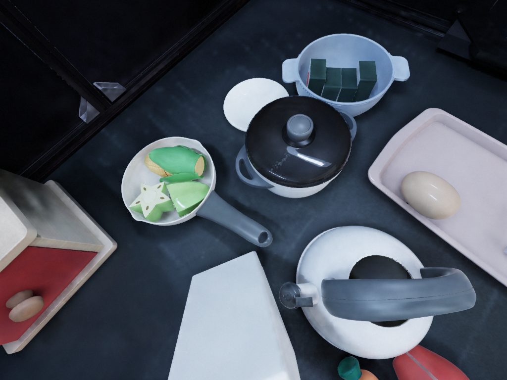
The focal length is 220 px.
For my lab report, what is the width of the black-lidded cookware at (287, 149)?
Answer: roughly 11.1 centimetres
What is the maximum extent of the toy vegetable?
Answer: roughly 7.4 centimetres
The toy vegetable — depth?
Answer: roughly 26.0 centimetres
How wide is the toy vegetable, for grasping purposes?
Answer: roughly 4.2 centimetres
Give me the range from the camera to the beige oval toy food.
Answer: roughly 23.1 centimetres
Let me check the distance from the toy pot at (280, 189) to the white kitchenware at (383, 302).
Answer: roughly 14.4 centimetres
